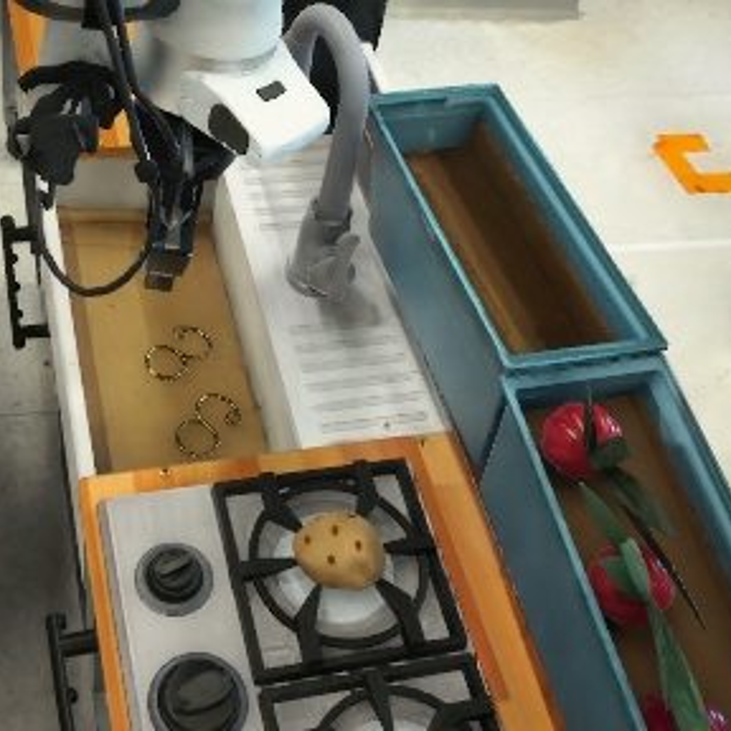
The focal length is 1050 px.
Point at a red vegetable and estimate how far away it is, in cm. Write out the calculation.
Location: (635, 572)
Edges: (617, 624), (672, 588)
Span in the image = √((672 - 617)² + (624 - 588)²) = 66 px
Physical span ≈ 3.2 cm
Depth = focal length × physical span / span in the image = 1050 × 3.2 / 66 = 50.9 cm
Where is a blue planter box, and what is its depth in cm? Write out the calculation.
Location: (420, 283)
Edges: (398, 299), (568, 189)
Span in the image = √((568 - 398)² + (299 - 189)²) = 202 px
Physical span ≈ 14.2 cm
Depth = focal length × physical span / span in the image = 1050 × 14.2 / 202 = 73.8 cm
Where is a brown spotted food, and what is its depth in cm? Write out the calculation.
Location: (359, 559)
Edges: (300, 566), (380, 539)
Span in the image = √((380 - 300)² + (566 - 539)²) = 84 px
Physical span ≈ 5.3 cm
Depth = focal length × physical span / span in the image = 1050 × 5.3 / 84 = 66.2 cm
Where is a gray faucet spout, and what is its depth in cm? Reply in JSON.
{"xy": [321, 19], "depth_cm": 71.2}
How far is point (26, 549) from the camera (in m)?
1.31
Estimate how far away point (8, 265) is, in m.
1.09
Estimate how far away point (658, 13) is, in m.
2.19
